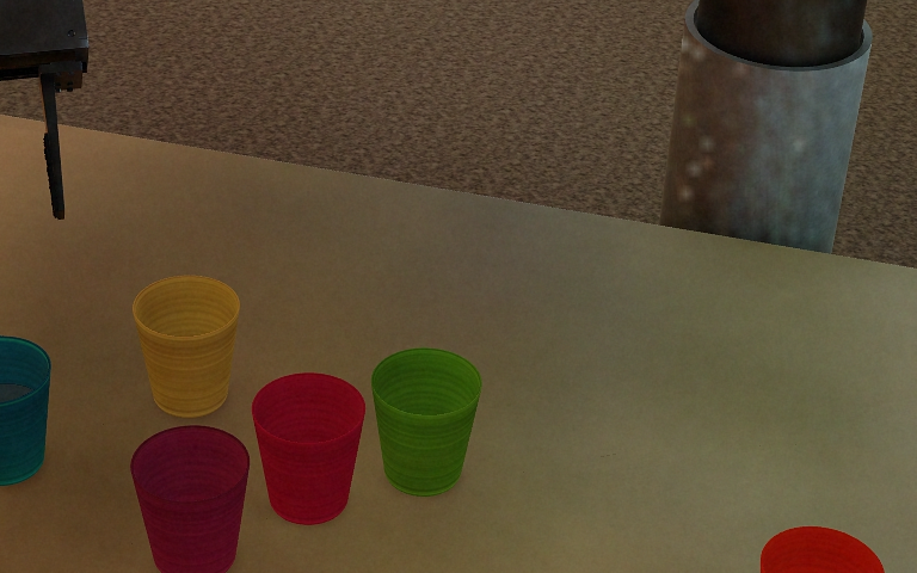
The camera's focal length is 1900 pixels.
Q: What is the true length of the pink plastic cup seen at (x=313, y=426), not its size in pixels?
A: about 0.3 ft
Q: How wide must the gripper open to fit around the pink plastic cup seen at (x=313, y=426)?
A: about 0.2 ft
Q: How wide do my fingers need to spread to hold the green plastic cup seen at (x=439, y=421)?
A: about 0.2 ft
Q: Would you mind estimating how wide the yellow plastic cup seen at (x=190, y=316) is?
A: about 0.2 ft
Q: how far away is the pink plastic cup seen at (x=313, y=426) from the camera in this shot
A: about 4.3 ft
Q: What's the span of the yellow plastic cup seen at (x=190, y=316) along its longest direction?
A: about 0.3 ft
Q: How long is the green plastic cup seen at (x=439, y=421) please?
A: about 0.3 ft
